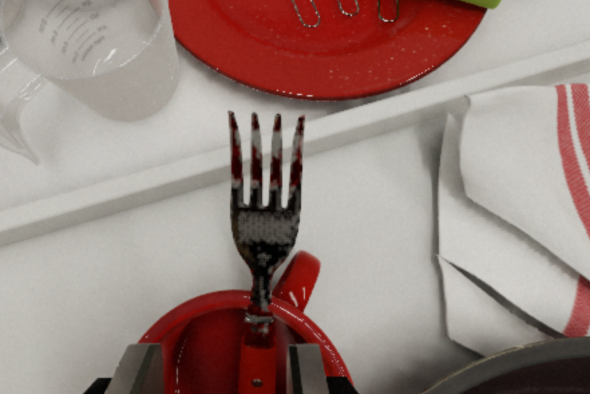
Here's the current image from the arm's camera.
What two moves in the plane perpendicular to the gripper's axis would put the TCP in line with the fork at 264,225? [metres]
0.010 metres right / 0.015 metres up.

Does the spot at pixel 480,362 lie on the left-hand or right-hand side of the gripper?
Right.

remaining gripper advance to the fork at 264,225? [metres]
About 0.050 metres.

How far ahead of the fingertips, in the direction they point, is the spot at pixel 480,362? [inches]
About 2.5 inches.

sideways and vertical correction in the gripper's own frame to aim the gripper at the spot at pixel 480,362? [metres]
0.101 metres right / 0.052 metres down.

